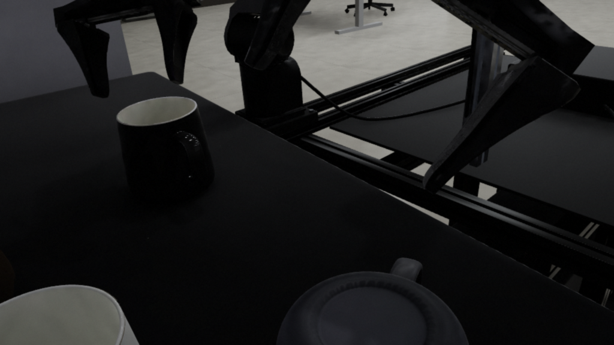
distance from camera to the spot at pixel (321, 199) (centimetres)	47.6
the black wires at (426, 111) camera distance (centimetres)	83.8
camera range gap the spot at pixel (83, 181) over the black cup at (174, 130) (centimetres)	8.6
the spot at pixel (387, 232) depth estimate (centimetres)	42.1
